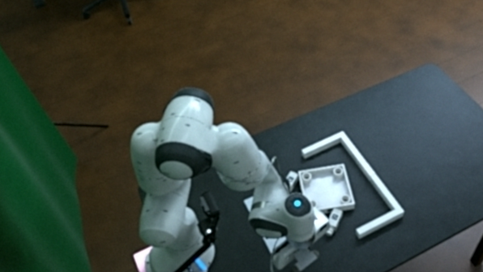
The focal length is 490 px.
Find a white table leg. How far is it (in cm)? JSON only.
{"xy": [335, 220], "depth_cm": 159.2}
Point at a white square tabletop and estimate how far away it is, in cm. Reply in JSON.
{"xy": [320, 183], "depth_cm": 171.6}
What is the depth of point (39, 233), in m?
1.87
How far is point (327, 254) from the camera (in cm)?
155.1
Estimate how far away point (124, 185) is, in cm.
267.4
